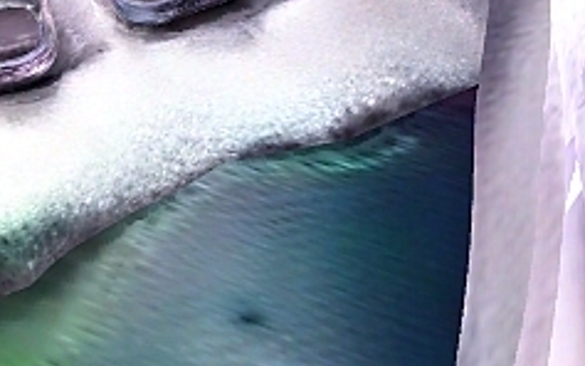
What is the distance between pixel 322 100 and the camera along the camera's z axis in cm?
24.3

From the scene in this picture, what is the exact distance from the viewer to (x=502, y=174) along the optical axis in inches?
7.96

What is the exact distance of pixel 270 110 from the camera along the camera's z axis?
0.241m

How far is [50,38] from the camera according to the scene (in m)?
0.239

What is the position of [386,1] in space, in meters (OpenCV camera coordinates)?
(0.030, -0.058, 0.265)

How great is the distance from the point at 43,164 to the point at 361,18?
0.109 metres

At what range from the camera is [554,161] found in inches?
7.34

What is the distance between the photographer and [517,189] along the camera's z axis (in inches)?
7.88

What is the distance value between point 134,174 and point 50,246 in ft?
0.108

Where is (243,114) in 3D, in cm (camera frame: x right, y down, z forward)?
(-1.5, -2.0, 24.0)

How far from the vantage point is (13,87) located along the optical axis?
0.800ft

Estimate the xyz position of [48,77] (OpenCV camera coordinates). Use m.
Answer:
(-0.076, -0.033, 0.247)

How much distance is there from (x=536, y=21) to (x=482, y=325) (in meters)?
0.095

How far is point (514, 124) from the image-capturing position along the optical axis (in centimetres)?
21.1

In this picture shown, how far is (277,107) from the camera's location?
0.242m
